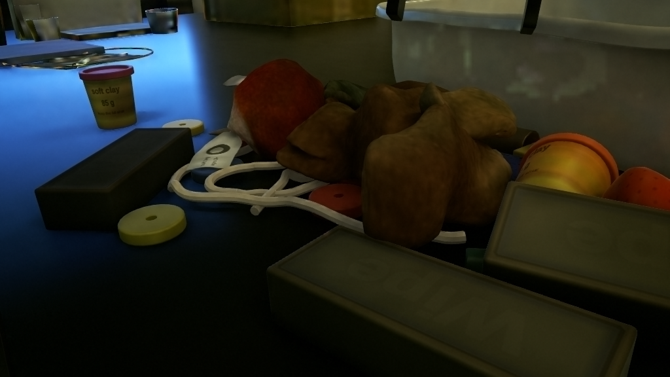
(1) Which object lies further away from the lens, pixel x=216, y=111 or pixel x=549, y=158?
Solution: pixel x=216, y=111
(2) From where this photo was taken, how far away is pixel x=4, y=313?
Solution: roughly 0.232 m
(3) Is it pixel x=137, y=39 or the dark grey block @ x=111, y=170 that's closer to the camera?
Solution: the dark grey block @ x=111, y=170
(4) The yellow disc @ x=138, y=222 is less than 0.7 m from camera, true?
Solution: yes
